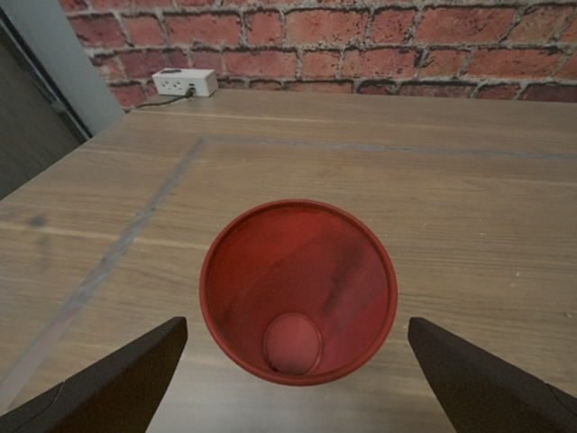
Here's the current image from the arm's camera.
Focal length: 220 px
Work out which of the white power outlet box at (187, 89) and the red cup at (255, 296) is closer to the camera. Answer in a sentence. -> The red cup is nearer.
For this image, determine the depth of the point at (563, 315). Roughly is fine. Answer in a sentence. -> The camera is 0.20 meters from the point at (563, 315).
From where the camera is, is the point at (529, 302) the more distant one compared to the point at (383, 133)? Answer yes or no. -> No.
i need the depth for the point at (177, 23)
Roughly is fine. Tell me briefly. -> About 0.51 meters.
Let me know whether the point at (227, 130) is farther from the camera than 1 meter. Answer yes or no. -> No.
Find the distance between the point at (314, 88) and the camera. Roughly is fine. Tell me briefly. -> Maybe 0.59 meters.
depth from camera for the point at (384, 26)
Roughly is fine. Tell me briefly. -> 0.48 meters.
